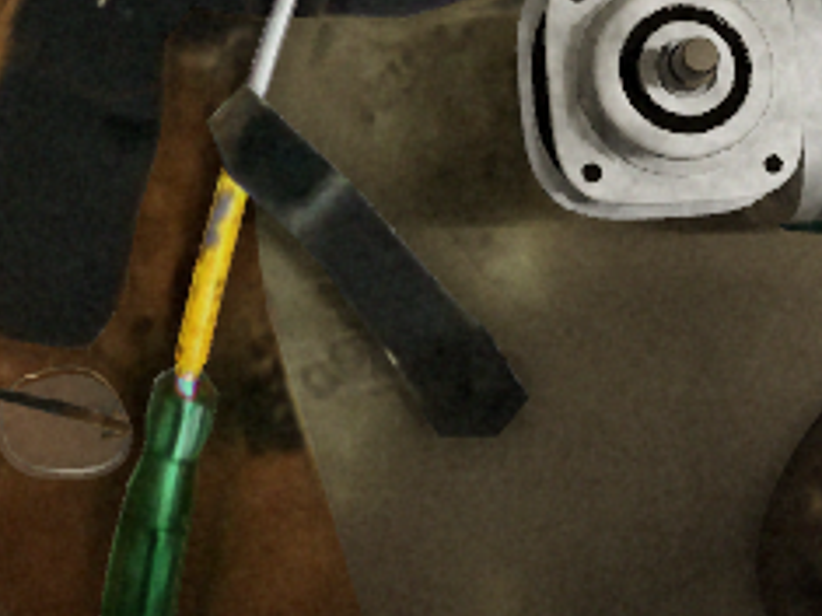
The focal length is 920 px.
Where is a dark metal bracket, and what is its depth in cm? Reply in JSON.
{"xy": [292, 187], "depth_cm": 25.0}
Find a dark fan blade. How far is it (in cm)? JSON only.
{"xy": [5, 187], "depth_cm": 26.1}
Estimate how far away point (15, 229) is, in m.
0.263
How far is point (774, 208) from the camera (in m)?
0.218
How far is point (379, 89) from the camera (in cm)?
26.3
